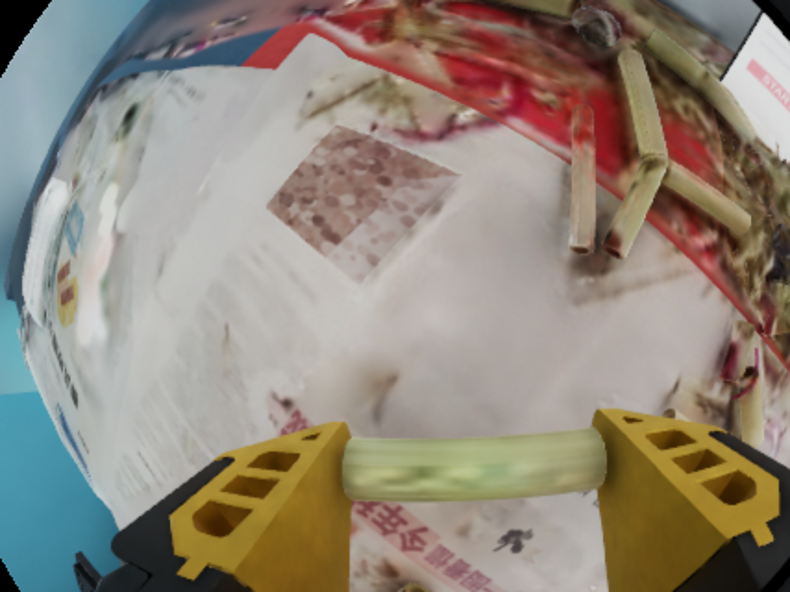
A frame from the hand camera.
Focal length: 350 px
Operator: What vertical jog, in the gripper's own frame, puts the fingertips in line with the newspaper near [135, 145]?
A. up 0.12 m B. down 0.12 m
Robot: A.
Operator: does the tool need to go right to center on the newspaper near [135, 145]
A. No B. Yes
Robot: A.
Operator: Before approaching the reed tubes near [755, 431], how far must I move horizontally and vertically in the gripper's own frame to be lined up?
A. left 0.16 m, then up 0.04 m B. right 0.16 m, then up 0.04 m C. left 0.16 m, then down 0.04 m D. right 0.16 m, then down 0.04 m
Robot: D.
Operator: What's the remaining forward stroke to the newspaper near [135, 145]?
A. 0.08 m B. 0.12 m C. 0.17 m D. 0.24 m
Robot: C.
